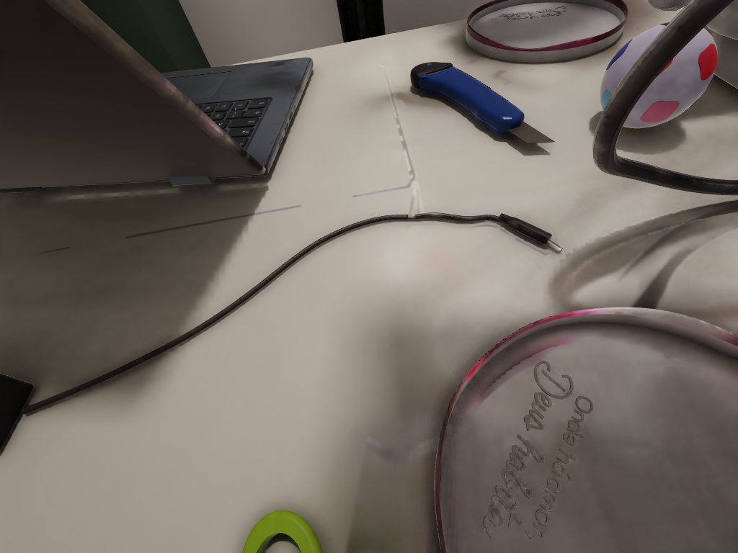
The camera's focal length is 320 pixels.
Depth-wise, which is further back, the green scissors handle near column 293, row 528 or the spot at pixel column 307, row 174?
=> the spot at pixel column 307, row 174
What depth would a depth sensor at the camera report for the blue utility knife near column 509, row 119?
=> roughly 10.6 in
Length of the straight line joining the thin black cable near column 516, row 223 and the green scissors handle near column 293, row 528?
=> roughly 8.2 in
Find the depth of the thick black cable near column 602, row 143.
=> roughly 5.7 in
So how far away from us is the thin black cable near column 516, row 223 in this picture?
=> roughly 8.5 in
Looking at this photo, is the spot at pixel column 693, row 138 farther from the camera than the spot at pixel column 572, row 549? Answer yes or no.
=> yes
